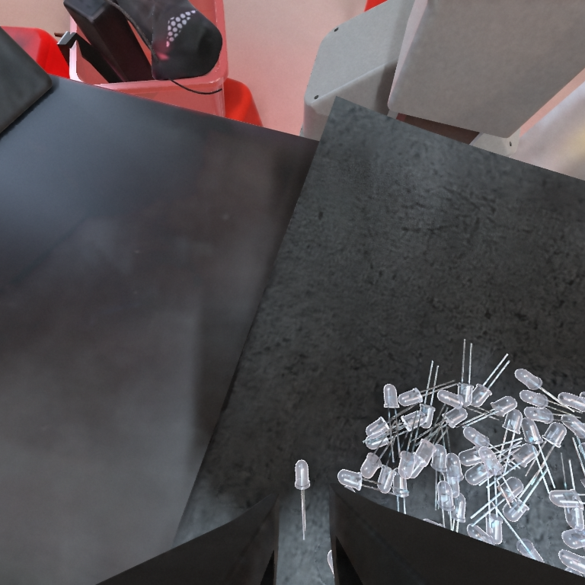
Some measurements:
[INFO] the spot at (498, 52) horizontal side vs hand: right
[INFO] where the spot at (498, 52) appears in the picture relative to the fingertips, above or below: above
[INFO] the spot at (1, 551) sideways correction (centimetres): 12 to the left
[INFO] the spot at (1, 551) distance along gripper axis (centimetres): 3
